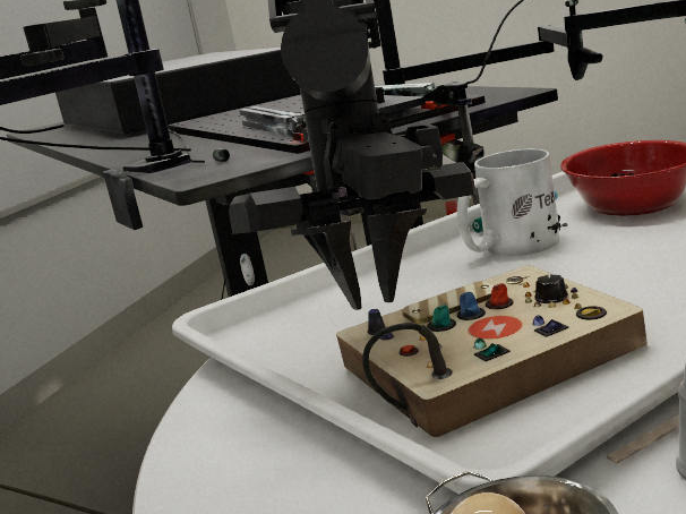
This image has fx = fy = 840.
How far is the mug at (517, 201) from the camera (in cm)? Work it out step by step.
Real span ≈ 10.7 cm
Opposite edges: (457, 210), (554, 197)
Apparent span = √((554 − 457)² + (210 − 197)²) = 98 px
Depth = focal length × real span / apparent span = 840 × 10.7 / 98 = 91.7 cm
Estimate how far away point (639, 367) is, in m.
0.615
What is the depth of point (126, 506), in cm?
189.9
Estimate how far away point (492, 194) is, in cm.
87.8
